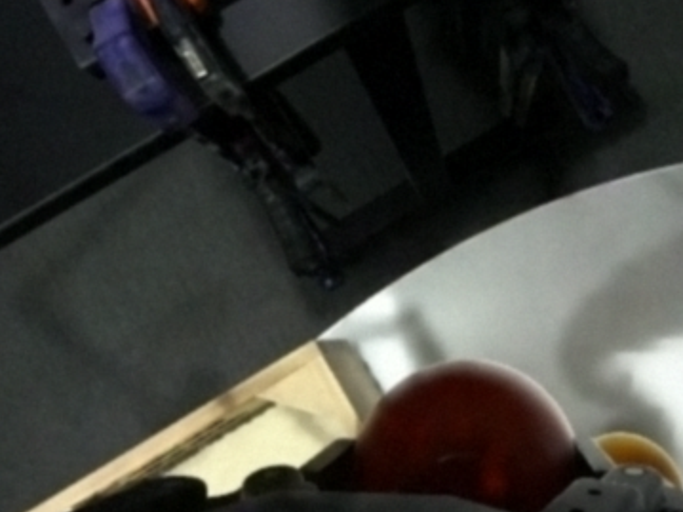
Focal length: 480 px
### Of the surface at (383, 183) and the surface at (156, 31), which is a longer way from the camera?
surface at (383, 183)

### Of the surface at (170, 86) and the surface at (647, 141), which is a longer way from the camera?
surface at (647, 141)

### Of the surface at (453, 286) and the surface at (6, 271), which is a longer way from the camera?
surface at (6, 271)

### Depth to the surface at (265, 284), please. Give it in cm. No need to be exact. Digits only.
113

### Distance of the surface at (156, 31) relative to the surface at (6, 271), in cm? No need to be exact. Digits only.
115

